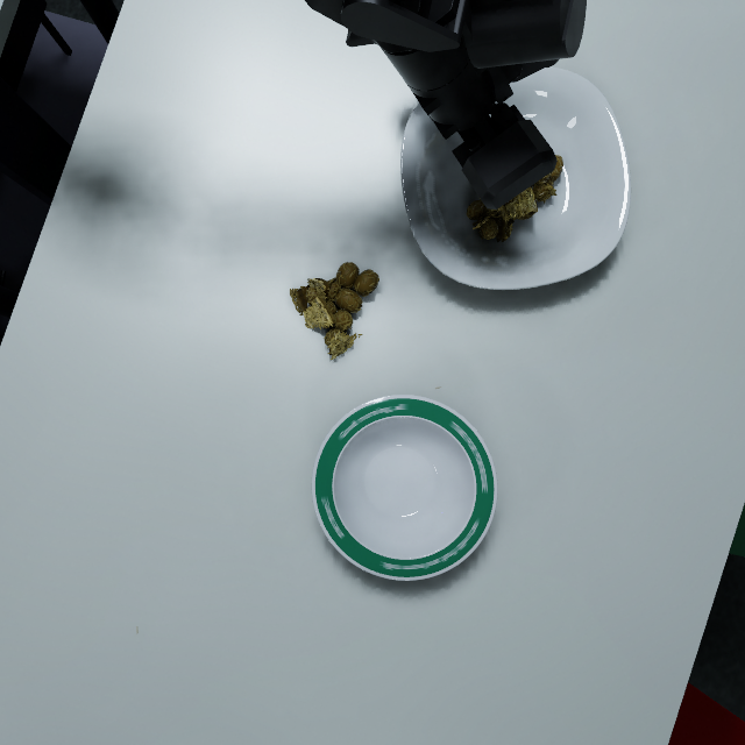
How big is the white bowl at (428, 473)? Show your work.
Real size ≈ 16.7 cm
Edges: (405, 394), (405, 580)
Size in pixels = 580 - 394 = 186 px
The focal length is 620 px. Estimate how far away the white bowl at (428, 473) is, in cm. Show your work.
Depth = focal length × real size / size in pixels = 620 × 16.7 / 186 = 55.7 cm
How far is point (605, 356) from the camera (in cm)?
59.9
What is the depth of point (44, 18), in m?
1.018
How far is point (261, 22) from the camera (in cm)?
64.4
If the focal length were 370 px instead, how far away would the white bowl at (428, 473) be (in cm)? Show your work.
Depth = focal length × real size / size in pixels = 370 × 16.7 / 186 = 33.2 cm
